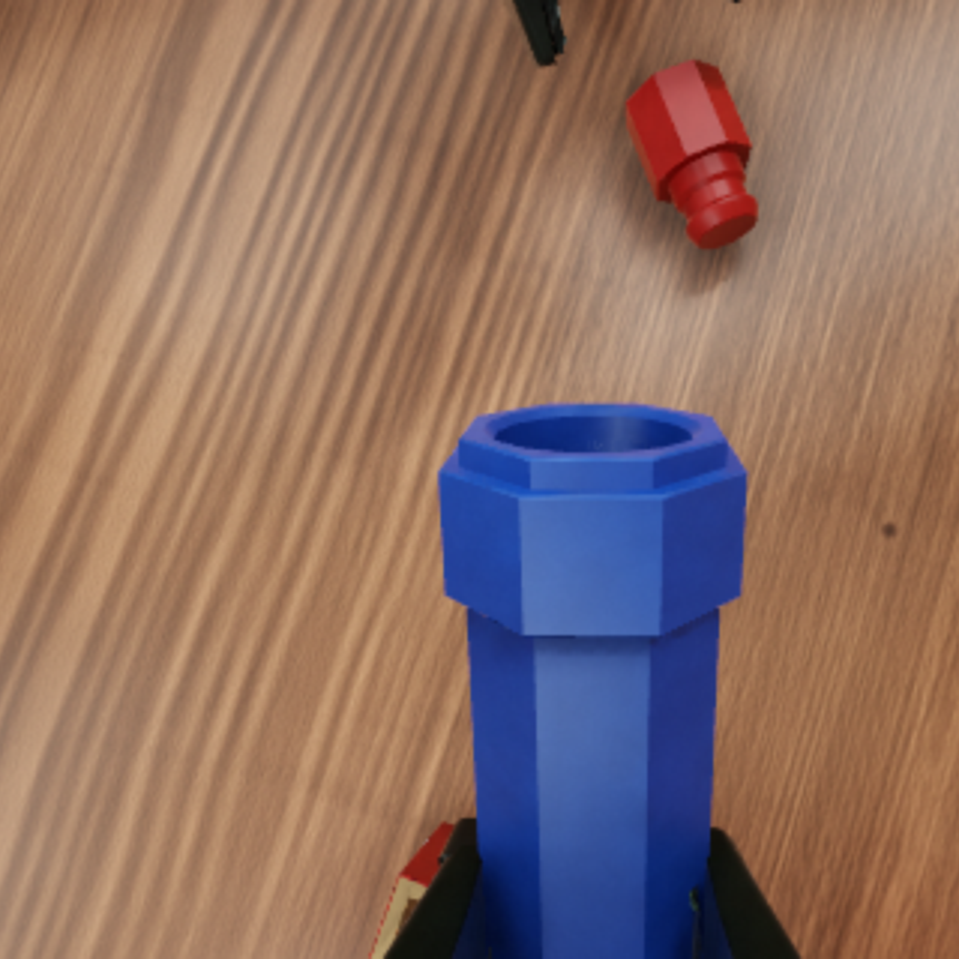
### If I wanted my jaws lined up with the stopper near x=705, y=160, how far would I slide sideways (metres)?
0.028 m to the right

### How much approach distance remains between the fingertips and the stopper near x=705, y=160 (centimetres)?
~15.5 cm

